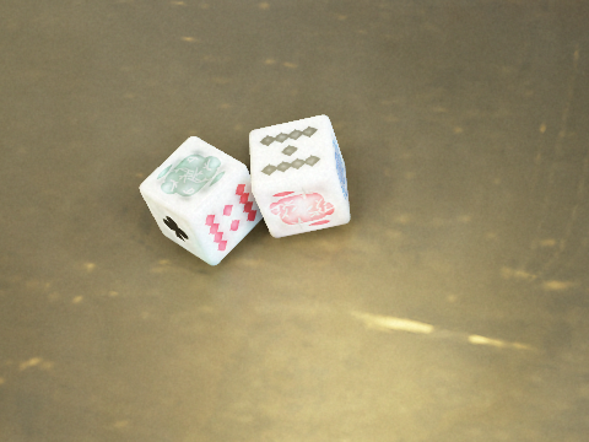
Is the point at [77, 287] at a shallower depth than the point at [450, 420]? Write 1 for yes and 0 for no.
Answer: 0
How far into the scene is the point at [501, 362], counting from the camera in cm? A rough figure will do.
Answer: ~23 centimeters.
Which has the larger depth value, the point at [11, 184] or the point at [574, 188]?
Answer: The point at [11, 184].
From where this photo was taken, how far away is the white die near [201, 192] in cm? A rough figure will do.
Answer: ~25 centimeters.
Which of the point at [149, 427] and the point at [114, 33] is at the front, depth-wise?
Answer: The point at [149, 427].
